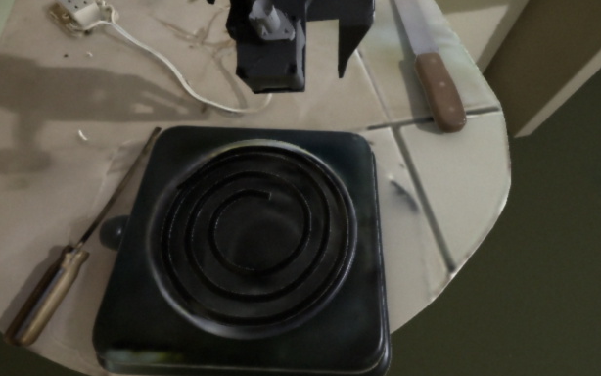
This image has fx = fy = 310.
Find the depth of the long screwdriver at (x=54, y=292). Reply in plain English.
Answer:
255 mm, roughly.
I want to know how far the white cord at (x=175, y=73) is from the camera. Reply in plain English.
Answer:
The camera is 385 mm from the white cord at (x=175, y=73).
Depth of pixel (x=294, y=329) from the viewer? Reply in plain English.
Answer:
That's 215 mm.
